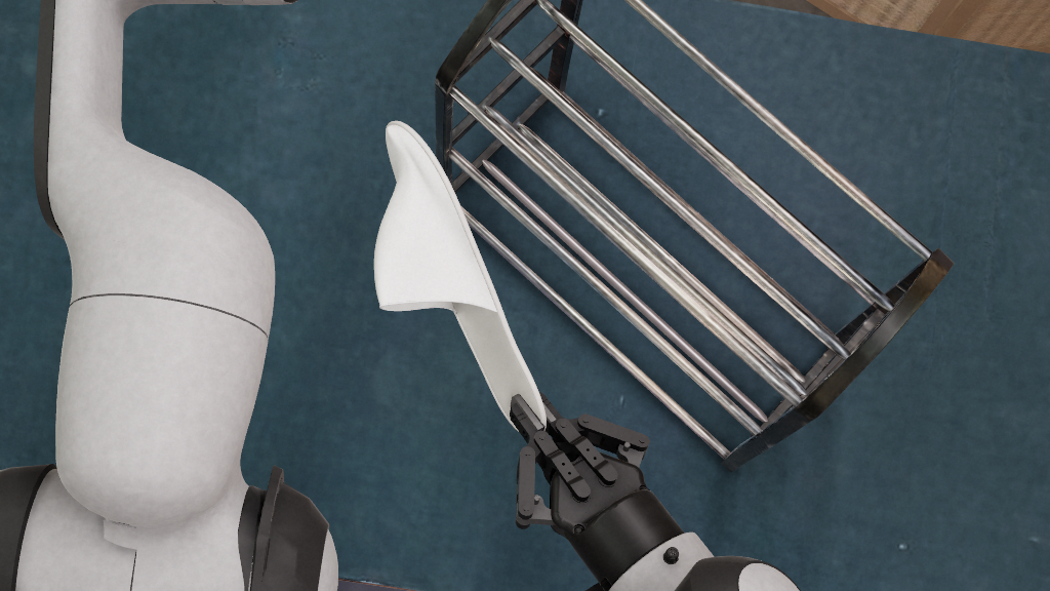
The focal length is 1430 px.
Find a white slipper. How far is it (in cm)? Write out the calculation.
Position in the image: (436, 231)
Edge pixels: (386, 310), (486, 268)
Size in pixels = sqrt((486 - 386)**2 + (310 - 268)**2) = 108 px
True size ~ 8.3 cm
Distance = focal length * true size / size in pixels = 1430 * 8.3 / 108 = 109.9 cm
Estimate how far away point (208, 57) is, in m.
1.598
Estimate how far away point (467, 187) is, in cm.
157.5
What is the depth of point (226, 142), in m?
1.576
